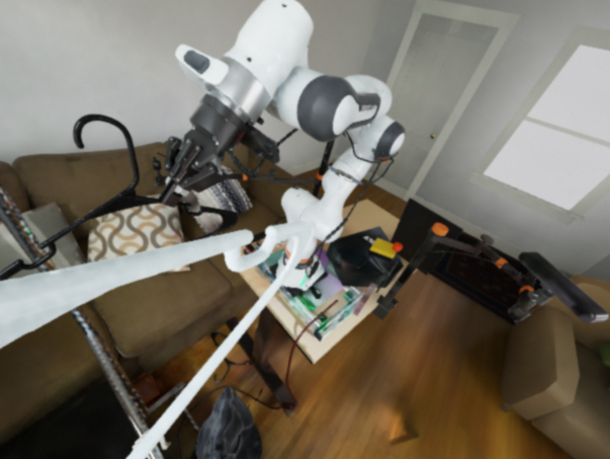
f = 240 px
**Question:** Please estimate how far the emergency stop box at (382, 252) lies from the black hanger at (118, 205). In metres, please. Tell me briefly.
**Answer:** About 0.975 meters, straight-line.

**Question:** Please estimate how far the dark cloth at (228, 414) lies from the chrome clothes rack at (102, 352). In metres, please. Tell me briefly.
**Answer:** About 0.366 meters, straight-line.

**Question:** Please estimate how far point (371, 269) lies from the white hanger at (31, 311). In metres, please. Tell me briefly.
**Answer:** About 1.060 meters, straight-line.

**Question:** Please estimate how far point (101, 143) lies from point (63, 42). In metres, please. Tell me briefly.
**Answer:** About 0.519 meters, straight-line.

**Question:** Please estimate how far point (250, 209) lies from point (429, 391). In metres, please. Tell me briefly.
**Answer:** About 1.766 meters, straight-line.

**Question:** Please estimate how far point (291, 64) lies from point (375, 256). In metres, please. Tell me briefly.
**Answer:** About 0.894 meters, straight-line.

